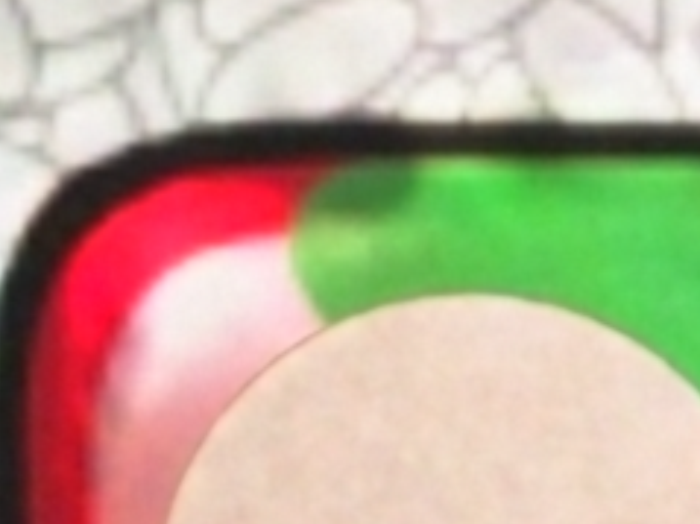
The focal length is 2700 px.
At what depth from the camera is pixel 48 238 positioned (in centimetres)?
6.7

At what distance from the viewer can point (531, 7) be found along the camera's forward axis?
0.217 feet

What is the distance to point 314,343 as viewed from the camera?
0.067 m

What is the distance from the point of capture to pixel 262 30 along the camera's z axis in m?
0.067

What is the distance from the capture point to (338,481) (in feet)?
0.219

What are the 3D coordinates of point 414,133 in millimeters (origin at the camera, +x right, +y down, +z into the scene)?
(2, -3, 67)

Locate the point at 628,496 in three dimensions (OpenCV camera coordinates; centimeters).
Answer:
(0.7, 0.6, 6.6)

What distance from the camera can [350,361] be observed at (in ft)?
0.218

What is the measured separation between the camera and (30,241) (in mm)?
67

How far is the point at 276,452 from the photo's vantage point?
0.067m

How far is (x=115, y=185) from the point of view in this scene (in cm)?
6.7
